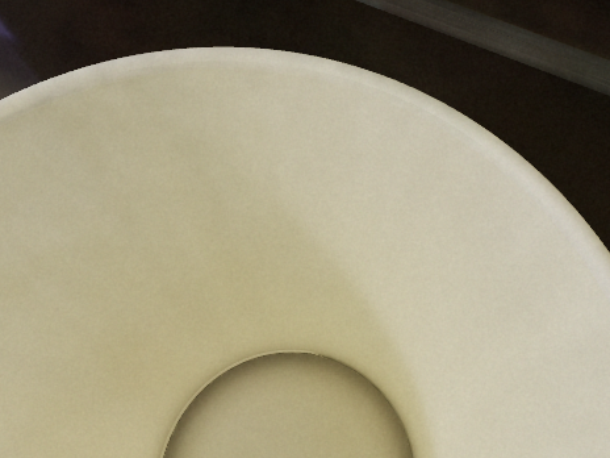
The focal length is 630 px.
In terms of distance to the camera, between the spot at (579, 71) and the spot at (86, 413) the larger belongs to the spot at (579, 71).
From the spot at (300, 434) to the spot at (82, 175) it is 94 mm.
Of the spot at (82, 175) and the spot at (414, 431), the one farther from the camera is the spot at (414, 431).
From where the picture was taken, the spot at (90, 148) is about 78 mm away.
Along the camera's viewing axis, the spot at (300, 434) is 152 mm out.
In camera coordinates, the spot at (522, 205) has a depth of 64 mm.
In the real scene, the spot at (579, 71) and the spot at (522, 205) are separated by 149 mm, point to point.
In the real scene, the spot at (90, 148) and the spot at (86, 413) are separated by 58 mm, point to point.
